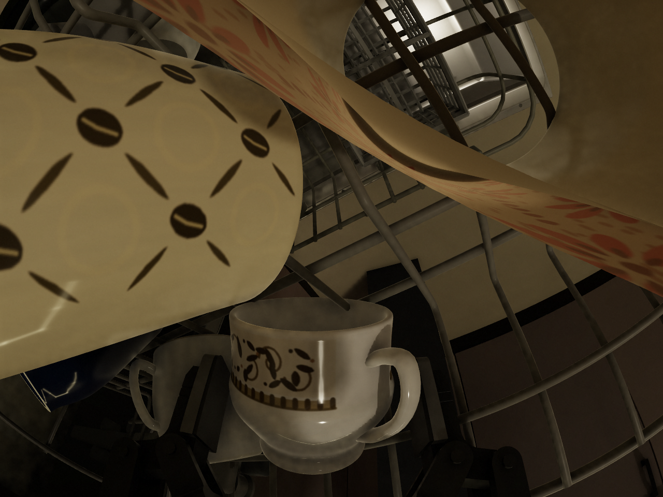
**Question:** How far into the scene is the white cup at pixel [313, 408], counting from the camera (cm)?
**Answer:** 8.3

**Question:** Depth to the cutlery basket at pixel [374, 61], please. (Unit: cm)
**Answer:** 24.2

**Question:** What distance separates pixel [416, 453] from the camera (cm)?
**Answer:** 9.0

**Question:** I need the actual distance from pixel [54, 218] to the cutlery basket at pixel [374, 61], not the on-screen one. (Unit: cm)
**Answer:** 28.6

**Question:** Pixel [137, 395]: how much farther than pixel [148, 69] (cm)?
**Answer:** 7.1

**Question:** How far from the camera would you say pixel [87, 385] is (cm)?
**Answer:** 8.2

